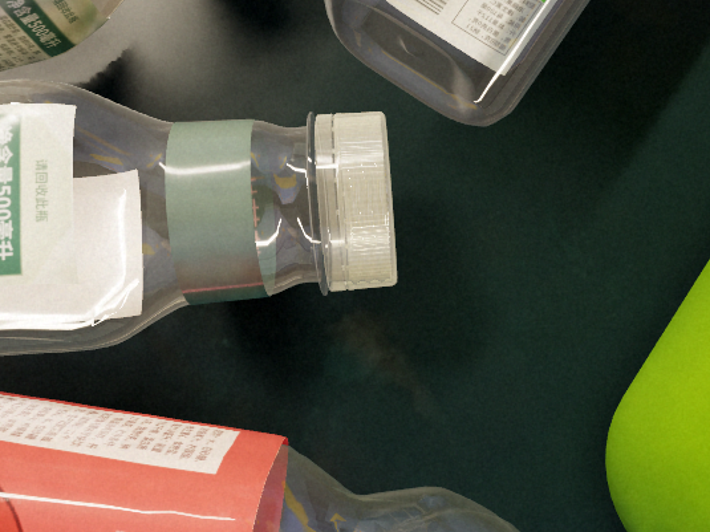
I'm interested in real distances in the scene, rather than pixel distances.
| the spot at pixel (301, 3) to the spot at pixel (206, 414) straight line | 113mm |
| the spot at pixel (206, 414) distance from lens | 251mm |
| lens-to-spot at pixel (301, 3) distance | 268mm |
| the spot at pixel (218, 29) depth from viewpoint | 267mm |
